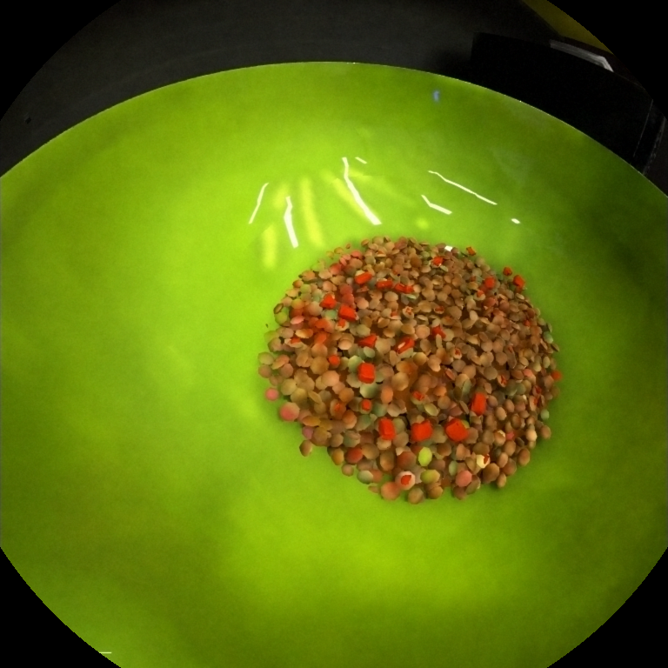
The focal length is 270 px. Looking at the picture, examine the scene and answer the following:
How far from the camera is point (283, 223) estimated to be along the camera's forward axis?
10.3 centimetres

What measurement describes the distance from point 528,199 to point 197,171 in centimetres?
14.3

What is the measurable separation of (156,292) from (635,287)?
0.17m

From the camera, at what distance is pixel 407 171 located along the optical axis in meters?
0.11

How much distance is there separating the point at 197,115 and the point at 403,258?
3.85 inches

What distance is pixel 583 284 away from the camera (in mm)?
84

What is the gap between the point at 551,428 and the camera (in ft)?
0.22

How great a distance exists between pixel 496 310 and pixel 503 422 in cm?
3.9

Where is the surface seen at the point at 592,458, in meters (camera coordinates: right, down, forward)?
(0.078, 0.038, 0.050)

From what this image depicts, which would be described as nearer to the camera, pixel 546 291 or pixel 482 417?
pixel 482 417

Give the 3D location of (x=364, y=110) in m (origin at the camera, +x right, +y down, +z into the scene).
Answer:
(0.014, -0.102, 0.095)

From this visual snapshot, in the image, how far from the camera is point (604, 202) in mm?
67

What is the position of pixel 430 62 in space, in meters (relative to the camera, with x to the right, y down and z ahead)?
(0.205, -0.576, 0.345)

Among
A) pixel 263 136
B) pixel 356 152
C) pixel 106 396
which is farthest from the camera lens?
pixel 356 152

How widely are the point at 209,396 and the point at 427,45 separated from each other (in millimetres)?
693

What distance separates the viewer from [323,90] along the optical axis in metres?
0.08

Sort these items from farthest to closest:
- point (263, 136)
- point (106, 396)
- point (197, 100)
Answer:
1. point (263, 136)
2. point (197, 100)
3. point (106, 396)

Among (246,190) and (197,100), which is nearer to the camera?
(197,100)

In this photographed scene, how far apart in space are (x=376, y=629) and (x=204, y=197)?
11.9 cm

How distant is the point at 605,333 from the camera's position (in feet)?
0.23

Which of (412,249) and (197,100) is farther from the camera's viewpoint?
(412,249)

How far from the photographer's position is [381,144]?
4.23 inches

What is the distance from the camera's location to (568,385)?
7.4cm
